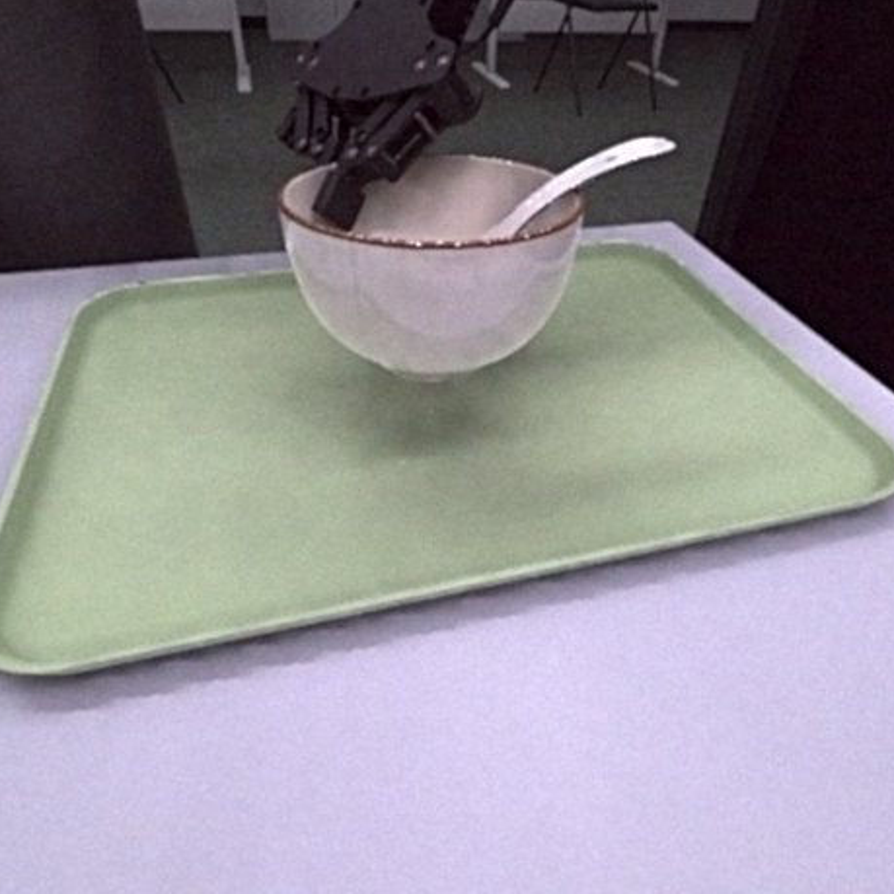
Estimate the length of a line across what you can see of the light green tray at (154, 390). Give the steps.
Actual span ≈ 38.5 cm
Opposite edges: (0, 499), (771, 338)
Span in the image = √((771 - 0)² + (499 - 338)²) = 788 px
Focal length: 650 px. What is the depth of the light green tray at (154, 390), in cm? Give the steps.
Distance = focal length × actual span / span in the image = 650 × 38.5 / 788 = 31.8 cm
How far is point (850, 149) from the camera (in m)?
1.25
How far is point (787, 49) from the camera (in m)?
1.33
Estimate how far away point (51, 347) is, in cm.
36.0
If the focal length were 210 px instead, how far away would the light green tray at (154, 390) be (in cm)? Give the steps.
Distance = focal length × actual span / span in the image = 210 × 38.5 / 788 = 10.3 cm
